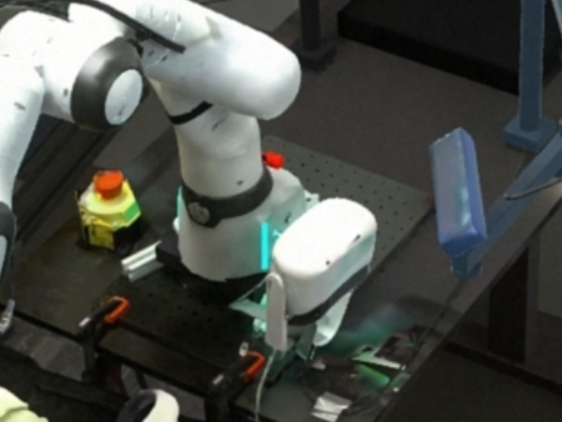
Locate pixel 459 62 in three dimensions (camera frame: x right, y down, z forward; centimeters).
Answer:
(28.1, -23.3, 351.7)

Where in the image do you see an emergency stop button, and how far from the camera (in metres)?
(122, 222), 3.199 metres

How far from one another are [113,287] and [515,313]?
3.921 ft

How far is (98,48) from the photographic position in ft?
8.51

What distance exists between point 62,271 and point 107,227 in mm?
97

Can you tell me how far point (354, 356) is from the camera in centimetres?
305.6

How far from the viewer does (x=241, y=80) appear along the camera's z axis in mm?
2836

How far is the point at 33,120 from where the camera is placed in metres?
2.56

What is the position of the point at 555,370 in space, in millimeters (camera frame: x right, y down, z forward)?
(517, 301, 4203)

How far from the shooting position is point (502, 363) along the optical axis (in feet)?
13.89

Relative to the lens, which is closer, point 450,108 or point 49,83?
point 49,83

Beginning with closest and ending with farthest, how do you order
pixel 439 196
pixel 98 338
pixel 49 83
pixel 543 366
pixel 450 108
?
1. pixel 439 196
2. pixel 49 83
3. pixel 98 338
4. pixel 450 108
5. pixel 543 366

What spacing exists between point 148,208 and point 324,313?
0.47 m

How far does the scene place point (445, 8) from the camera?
3.60 meters

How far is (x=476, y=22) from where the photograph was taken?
140.31 inches

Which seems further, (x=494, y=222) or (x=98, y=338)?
(x=98, y=338)

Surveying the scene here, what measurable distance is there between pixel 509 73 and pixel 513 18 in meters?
0.14

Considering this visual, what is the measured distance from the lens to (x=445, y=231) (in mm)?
2383
